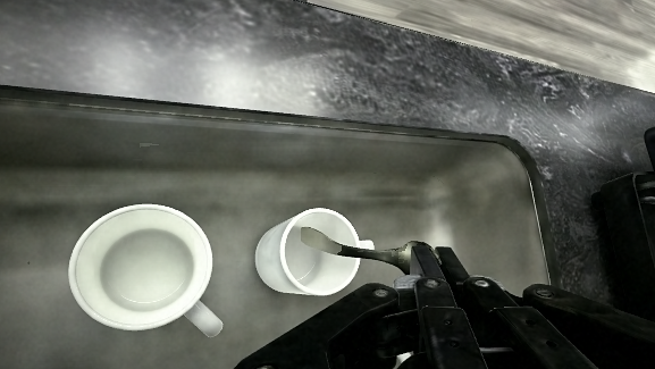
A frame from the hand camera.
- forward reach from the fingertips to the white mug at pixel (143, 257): 11.8 cm
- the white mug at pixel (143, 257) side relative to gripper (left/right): left
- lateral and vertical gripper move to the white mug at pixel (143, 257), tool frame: 20.8 cm to the left, then 4.5 cm down
